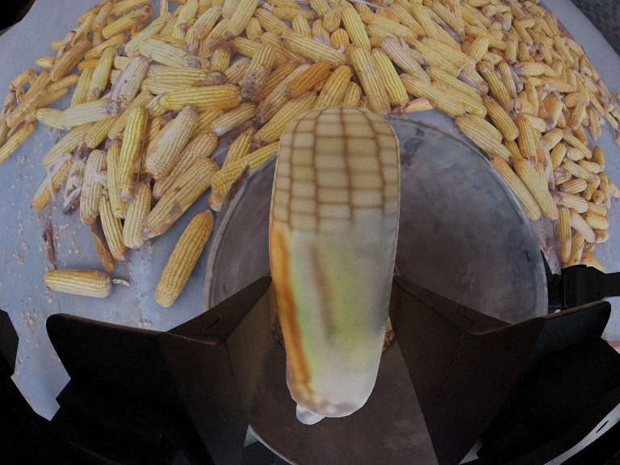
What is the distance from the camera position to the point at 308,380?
0.328ft

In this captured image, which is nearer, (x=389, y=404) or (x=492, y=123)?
(x=389, y=404)

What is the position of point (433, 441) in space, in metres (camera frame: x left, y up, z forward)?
(-0.036, -0.062, 0.061)

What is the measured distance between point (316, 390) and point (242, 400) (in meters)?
0.045

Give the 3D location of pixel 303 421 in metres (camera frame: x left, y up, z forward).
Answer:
(0.003, -0.109, 0.137)

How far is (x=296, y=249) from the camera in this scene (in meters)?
0.084

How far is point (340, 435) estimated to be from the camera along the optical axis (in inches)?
8.72

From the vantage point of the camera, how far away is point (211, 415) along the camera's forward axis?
0.151 feet

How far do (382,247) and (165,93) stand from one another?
69.4 cm

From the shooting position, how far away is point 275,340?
45.1cm

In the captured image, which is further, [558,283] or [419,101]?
[419,101]

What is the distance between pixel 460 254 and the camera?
12.96 inches

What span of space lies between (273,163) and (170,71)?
545 mm

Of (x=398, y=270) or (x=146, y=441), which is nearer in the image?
(x=146, y=441)

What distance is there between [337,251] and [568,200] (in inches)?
38.21

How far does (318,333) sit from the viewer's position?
3.53 inches

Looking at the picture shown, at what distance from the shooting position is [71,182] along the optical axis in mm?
471
